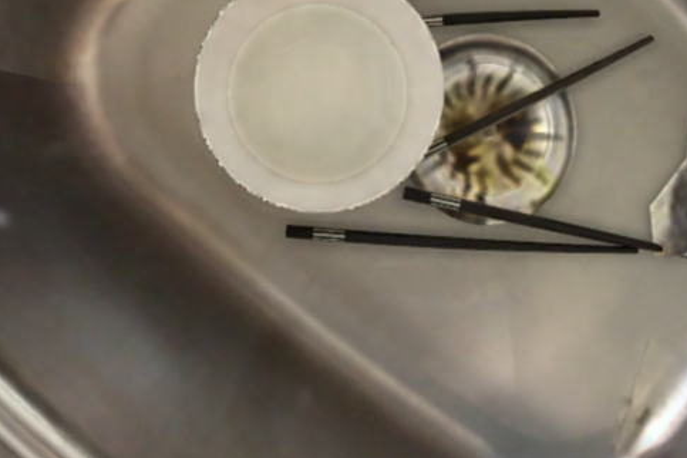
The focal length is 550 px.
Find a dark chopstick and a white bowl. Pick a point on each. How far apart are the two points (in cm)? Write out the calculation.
Dark chopstick: at (441, 243), depth: about 31.7 cm
White bowl: at (322, 68), depth: about 29.1 cm
Gap across the image: about 12.1 cm
Depth gap = 31.7 - 29.1 = 2.6 cm
Total distance = sqrt(gap across the image^2 + depth gap^2) = sqrt(12.1^2 + 2.6^2) = 12.4 cm
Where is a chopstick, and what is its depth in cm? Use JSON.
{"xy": [652, 246], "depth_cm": 32.4}
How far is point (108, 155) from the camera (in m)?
0.304
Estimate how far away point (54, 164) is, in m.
0.256
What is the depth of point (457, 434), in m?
0.315
